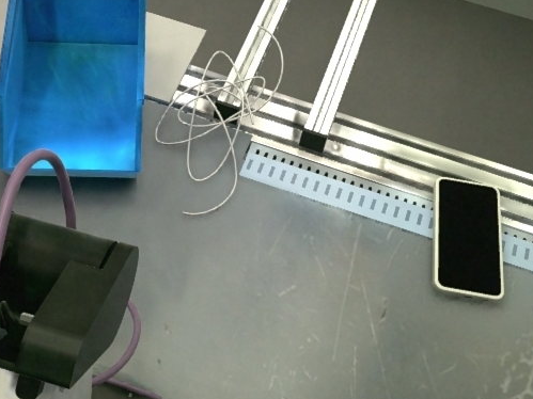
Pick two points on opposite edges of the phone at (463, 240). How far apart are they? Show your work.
True size: about 8.1 cm
Edges: (432, 240), (502, 240)
Size in pixels = 502 - 432 = 70 px
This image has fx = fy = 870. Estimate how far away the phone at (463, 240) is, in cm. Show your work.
Depth = focal length * true size / size in pixels = 870 * 8.1 / 70 = 100.7 cm
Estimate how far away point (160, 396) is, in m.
0.88
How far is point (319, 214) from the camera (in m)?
1.01
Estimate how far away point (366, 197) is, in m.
1.03
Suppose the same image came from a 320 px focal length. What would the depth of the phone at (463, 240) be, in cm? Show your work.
Depth = focal length * true size / size in pixels = 320 * 8.1 / 70 = 37.0 cm
